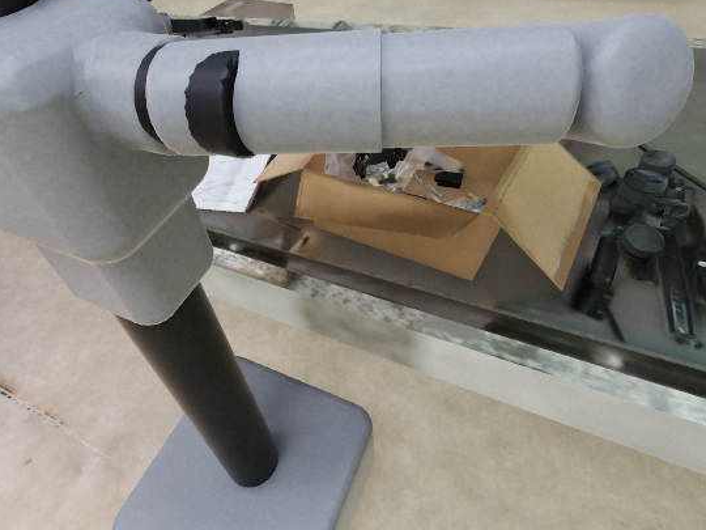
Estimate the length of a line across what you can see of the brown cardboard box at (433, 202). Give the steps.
Actual span ≈ 43.8 cm
Endpoints: (299, 189), (588, 218)
Apparent span = √((588 - 299)² + (218 - 189)²) = 290 px
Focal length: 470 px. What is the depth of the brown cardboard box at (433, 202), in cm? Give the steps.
Distance = focal length × actual span / apparent span = 470 × 43.8 / 290 = 71.0 cm
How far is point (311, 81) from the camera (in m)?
0.318
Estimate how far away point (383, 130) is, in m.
0.330
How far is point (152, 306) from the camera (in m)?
0.578
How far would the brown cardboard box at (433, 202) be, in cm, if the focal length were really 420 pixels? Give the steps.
Distance = focal length × actual span / apparent span = 420 × 43.8 / 290 = 63.4 cm
